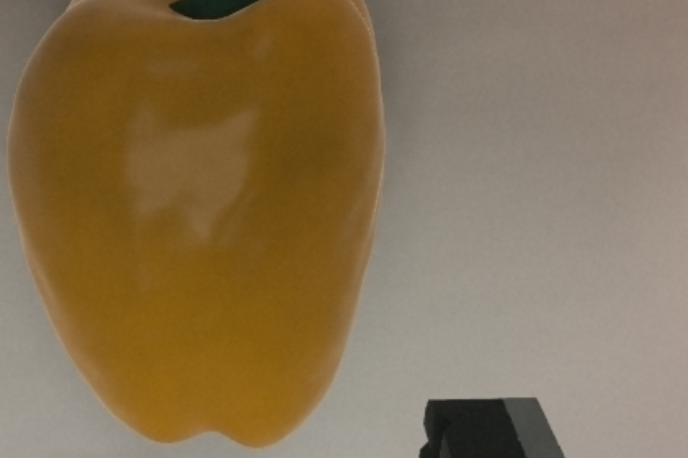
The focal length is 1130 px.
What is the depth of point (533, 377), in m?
0.301
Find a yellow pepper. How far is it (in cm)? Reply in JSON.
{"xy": [252, 156], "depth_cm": 18.9}
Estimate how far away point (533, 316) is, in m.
0.290
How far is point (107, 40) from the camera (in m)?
0.188
